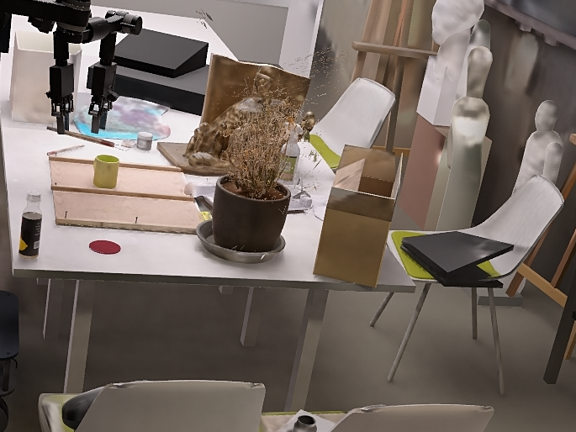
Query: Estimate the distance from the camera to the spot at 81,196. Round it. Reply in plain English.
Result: In this image, the depth of the spot at 81,196 is roughly 3.4 meters.
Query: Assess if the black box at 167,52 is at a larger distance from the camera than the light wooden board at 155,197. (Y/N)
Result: Y
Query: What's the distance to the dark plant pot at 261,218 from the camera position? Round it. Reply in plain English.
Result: From the viewpoint of this photo, the dark plant pot at 261,218 is 3.1 meters away.
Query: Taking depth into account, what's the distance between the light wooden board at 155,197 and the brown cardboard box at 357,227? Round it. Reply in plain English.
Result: Between the light wooden board at 155,197 and the brown cardboard box at 357,227, the distance is 0.8 meters.
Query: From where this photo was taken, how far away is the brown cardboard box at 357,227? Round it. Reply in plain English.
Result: The brown cardboard box at 357,227 has a depth from the camera of 3.1 meters.
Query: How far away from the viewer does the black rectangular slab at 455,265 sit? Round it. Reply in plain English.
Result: Along the camera's viewing axis, the black rectangular slab at 455,265 is 4.0 meters out.
